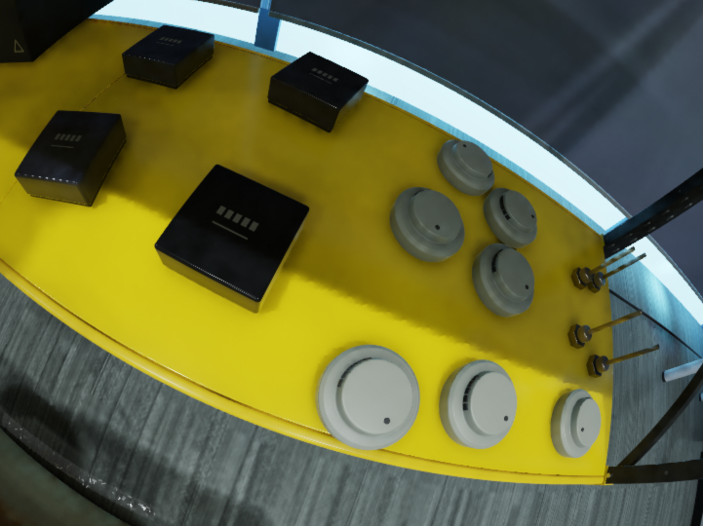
* **viewer distance to pixel 264,437 (centimetres):** 43
* **pixel 504,331/the small black box seen at 233,231 farther from lens:** pixel 504,331
* **depth of pixel 340,186 (centimetres):** 39
* **greater camera distance (pixel 58,249, pixel 286,483):** pixel 286,483
* **pixel 539,224 range from camera (centimetres):** 49
